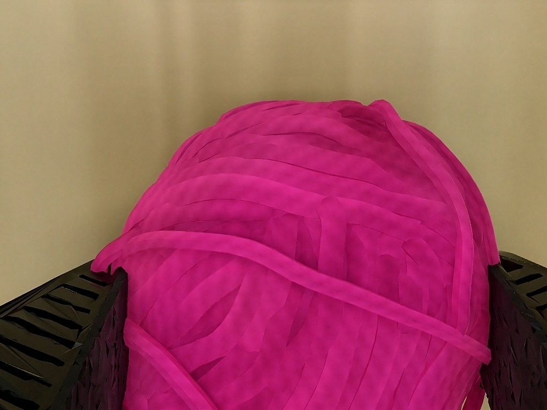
How much distance separates the camera from the spot at pixel 362,295? (Unit: inches) 3 inches.
How much distance separates the camera from the spot at pixel 80,131? (Unit: inches) 6 inches.
How far back from the lens is the spot at pixel 132,331? (Unit: inches) 3 inches.
If I'm looking through this camera, how far away is the spot at pixel 264,233? (Unit: inches) 3 inches.
For this image, determine the depth of the spot at pixel 476,228. (Unit: inches) 3 inches.
If you stretched a string from the spot at pixel 264,233 straight to the spot at pixel 80,131, how long would it be? (Unit: inches) 4 inches.
What is the direct line distance between the spot at pixel 362,295 and the spot at pixel 185,341? (Unit: inches) 1 inch.
Give me the depth of the spot at pixel 60,334. (Unit: inches) 3 inches.
